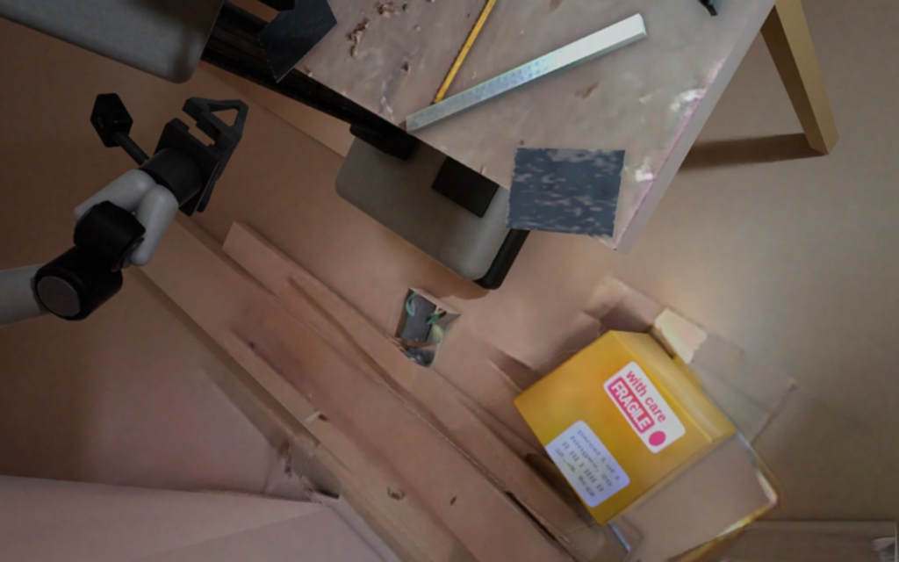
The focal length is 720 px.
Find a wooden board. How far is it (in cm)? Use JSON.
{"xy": [478, 441], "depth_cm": 164.3}
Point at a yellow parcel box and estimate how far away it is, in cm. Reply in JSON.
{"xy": [595, 406], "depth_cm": 132.6}
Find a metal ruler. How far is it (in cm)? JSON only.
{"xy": [544, 68], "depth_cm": 80.1}
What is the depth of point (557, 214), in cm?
78.8
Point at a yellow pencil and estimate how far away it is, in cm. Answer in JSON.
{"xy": [491, 3], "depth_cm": 85.2}
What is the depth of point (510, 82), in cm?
82.2
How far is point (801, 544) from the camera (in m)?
1.151
